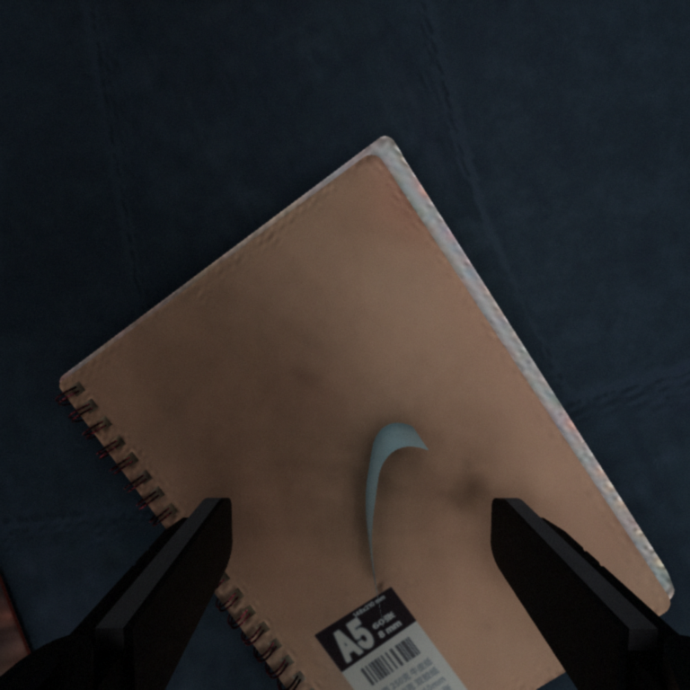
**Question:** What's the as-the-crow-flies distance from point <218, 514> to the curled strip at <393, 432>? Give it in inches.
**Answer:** 2.3 in

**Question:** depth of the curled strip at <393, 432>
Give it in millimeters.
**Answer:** 86 mm

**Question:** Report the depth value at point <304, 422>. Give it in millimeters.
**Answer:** 94 mm

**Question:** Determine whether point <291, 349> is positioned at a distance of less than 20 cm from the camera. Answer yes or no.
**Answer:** Yes

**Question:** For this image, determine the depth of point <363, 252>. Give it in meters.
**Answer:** 0.091 m

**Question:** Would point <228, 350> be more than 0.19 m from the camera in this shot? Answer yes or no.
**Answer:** No

